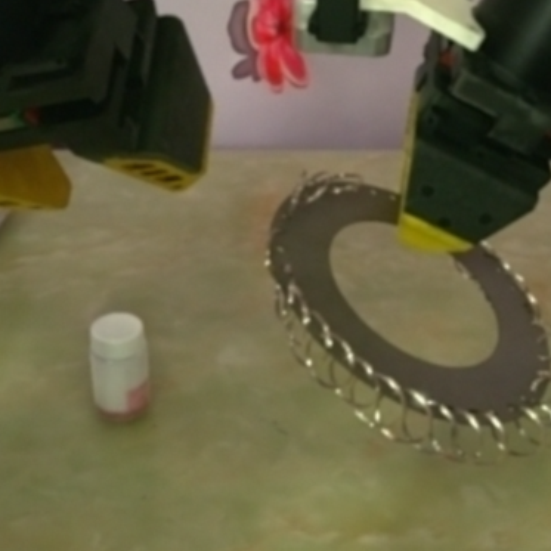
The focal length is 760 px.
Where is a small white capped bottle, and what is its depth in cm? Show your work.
Position in the image: (132, 393)
Edge pixels: (93, 383), (149, 379)
Span in pixels = √((149 − 93)² + (383 − 379)²) = 56 px
Physical span ≈ 2.8 cm
Distance = focal length × physical span / span in pixels = 760 × 2.8 / 56 = 38.0 cm
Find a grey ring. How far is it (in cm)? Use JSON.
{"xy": [412, 380], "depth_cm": 28.9}
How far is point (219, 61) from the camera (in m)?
0.699
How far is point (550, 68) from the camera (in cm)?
29.8
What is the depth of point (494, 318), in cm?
51.4
